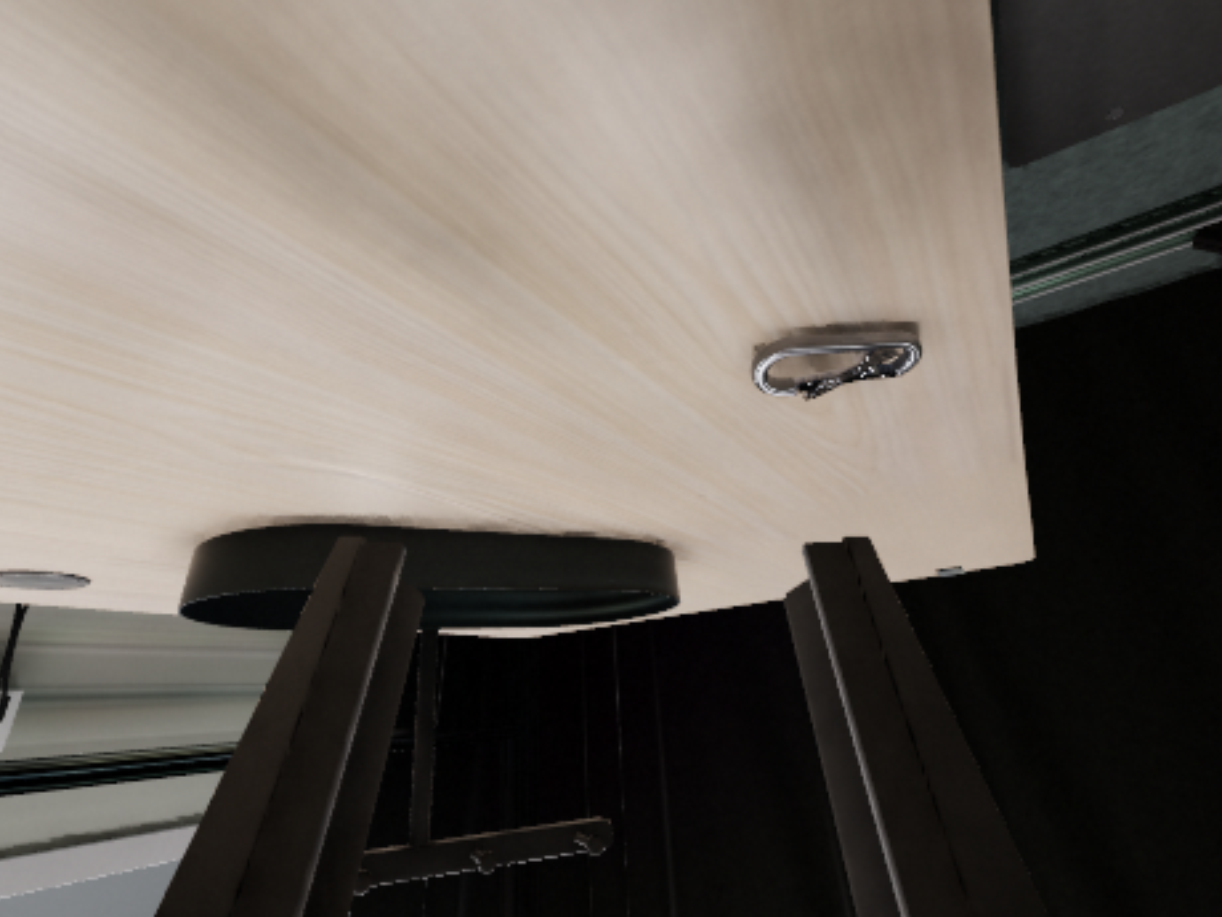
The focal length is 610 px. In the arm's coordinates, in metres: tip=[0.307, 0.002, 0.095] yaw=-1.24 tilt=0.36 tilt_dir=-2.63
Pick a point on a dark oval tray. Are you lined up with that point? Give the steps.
Dark oval tray: pixel (596, 572)
Going straight down, the gripper lands at: (589, 305)
Offset right in the image ~ -0.004 m
Offset up in the image ~ -0.233 m
Image right, in the arm's axes = (cos(yaw), sin(yaw)) = (cos(-1.24), sin(-1.24)) = (0.325, -0.946)
Image up, in the arm's axes = (-sin(yaw), cos(yaw)) = (0.946, 0.325)
Move = offset right * image right + offset up * image up = -0.004 * (0.325, -0.946) + (-0.233) * (0.946, 0.325) = (-0.222, -0.072) m
Target = tip + move = (0.307, 0.002) + (-0.222, -0.072) = (0.085, -0.070) m
Length of the move = sqrt((-0.222)**2 + (-0.072)**2) = 0.233 m
Lined up (within 0.02 m)? 0.233 >= 0.02, so no
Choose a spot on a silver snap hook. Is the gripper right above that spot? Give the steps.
Silver snap hook: pixel (907, 341)
Going straight down, the gripper lands at: (589, 305)
Offset right in the image ~ 0.089 m
Offset up in the image ~ -0.018 m
Image right, in the arm's axes = (cos(yaw), sin(yaw)) = (cos(-1.24), sin(-1.24)) = (0.325, -0.946)
Image up, in the arm's axes = (-sin(yaw), cos(yaw)) = (0.946, 0.325)
Move = offset right * image right + offset up * image up = 0.089 * (0.325, -0.946) + (-0.018) * (0.946, 0.325) = (0.012, -0.090) m
Target = tip + move = (0.307, 0.002) + (0.012, -0.090) = (0.319, -0.088) m
Length of the move = sqrt(0.012**2 + (-0.090)**2) = 0.091 m
Lined up (within 0.02 m)? 0.091 >= 0.02, so no
